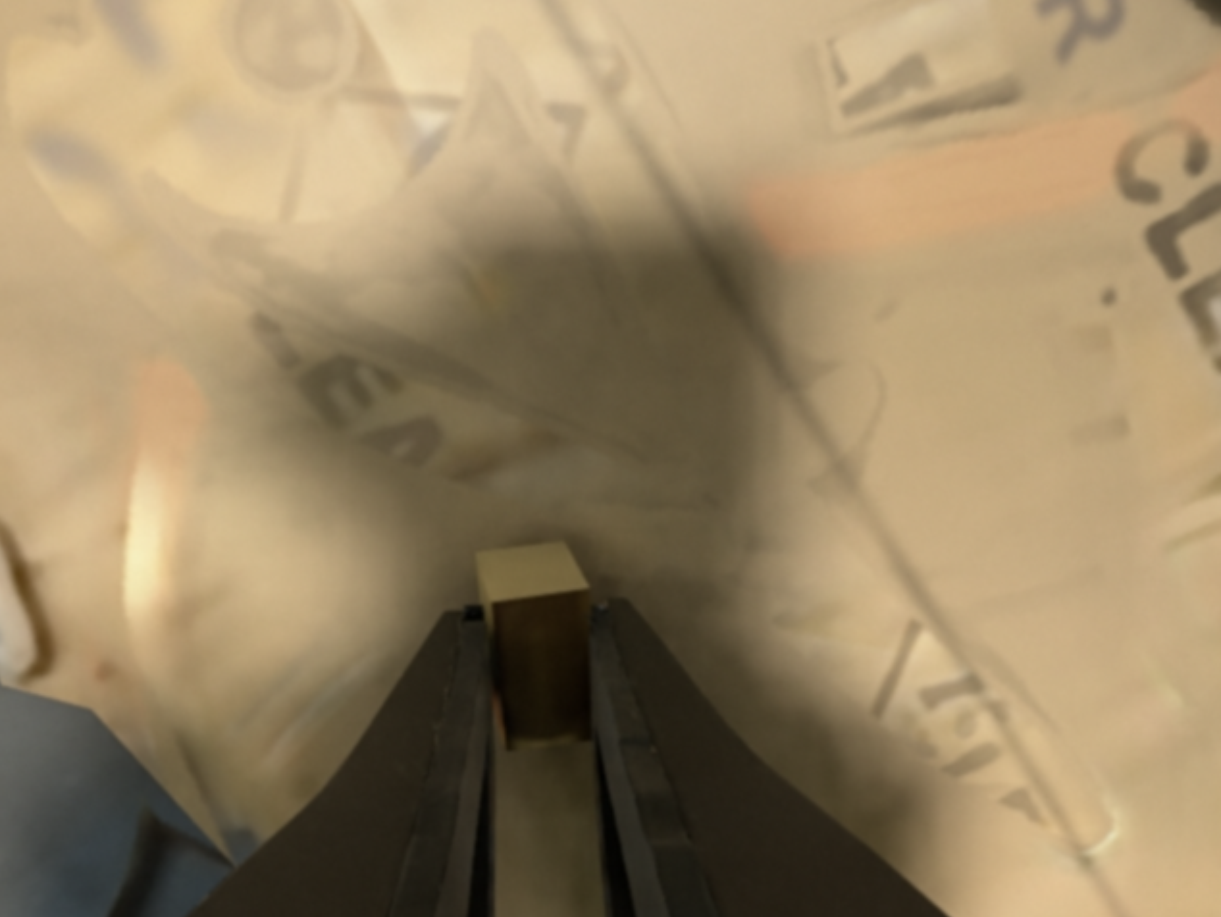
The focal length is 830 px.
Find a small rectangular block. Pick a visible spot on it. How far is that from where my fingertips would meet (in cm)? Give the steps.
Where the fingertips would meet: at (538, 647), depth ~ 9.7 cm
Small rectangular block: at (551, 663), depth ~ 8.9 cm
Forward = object depth - fingertip depth = 8.9 - 9.7 = -0.8 cm
Right of the fingertips ~ 0.1 cm
Down from the fingertips ~ -0.1 cm
Distance = sqrt(forward**2 + right**2 + down**2) = sqrt((-0.8)**2 + 0.1**2 + (-0.1)**2) = 0.8 cm
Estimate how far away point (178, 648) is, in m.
0.11
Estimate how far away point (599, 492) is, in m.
0.10
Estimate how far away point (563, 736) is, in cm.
9.2
